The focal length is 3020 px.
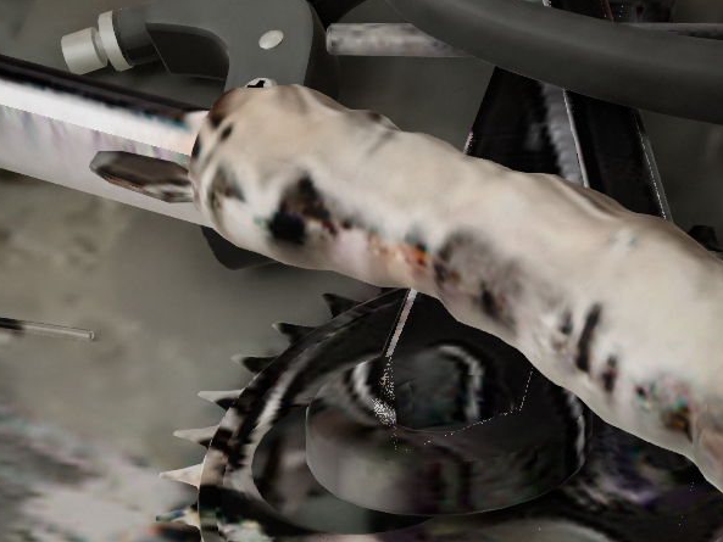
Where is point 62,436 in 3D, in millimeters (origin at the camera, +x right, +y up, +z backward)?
(-59, -33, -600)

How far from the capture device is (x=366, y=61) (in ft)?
2.243

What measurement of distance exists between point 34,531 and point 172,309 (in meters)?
0.066

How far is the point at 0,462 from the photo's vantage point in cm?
59.6

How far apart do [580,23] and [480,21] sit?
0.066ft

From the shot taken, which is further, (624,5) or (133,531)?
(624,5)

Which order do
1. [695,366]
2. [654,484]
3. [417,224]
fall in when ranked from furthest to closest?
[654,484] → [417,224] → [695,366]

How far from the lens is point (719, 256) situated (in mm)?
617

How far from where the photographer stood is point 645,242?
1.671 ft

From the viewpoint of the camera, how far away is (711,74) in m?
0.603

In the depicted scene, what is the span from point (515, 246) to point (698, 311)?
1.48 inches

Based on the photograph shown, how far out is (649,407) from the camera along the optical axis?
0.495 meters

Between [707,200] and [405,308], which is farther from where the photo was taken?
[707,200]

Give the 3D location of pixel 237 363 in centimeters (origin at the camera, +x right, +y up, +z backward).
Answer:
(-2.5, -1.9, -61.3)

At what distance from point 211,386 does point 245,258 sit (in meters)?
0.029

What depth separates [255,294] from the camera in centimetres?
62.8

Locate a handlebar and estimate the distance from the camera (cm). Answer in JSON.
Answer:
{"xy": [411, 222], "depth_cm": 52.9}

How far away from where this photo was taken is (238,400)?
1.949 feet
